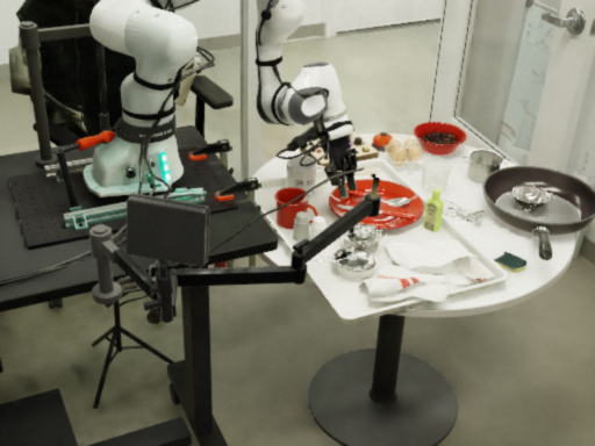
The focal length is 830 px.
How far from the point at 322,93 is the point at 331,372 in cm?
111.0

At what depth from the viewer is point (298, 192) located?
218.6 centimetres

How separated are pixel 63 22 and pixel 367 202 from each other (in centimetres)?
165.8

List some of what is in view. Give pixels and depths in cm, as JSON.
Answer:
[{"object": "green bottle", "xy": [435, 208], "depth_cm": 213.8}, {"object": "office chair", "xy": [209, 91], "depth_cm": 300.6}, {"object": "grey shaker", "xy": [300, 232], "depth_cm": 210.2}, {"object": "white cloth", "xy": [472, 271], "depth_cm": 200.9}, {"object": "clear measuring cup", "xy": [432, 172], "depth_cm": 229.9}]

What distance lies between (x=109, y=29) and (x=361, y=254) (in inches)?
30.91

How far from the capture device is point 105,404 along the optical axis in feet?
8.594

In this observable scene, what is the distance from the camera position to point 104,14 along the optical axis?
67.38 inches

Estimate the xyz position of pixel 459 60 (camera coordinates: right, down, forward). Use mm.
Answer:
(699, -699, 3581)

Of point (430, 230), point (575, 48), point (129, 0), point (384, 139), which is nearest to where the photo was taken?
point (129, 0)

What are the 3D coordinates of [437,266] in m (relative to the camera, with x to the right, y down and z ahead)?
(0.333, 0.104, 1.975)

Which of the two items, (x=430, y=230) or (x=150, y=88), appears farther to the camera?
(x=430, y=230)

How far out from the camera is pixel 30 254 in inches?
66.35

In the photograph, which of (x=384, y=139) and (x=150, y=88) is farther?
(x=384, y=139)

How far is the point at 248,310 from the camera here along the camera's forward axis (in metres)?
3.044

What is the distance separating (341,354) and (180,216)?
1.701 meters

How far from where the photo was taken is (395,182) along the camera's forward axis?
2.384m

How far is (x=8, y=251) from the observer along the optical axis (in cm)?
169.4

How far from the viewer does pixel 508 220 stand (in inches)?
85.79
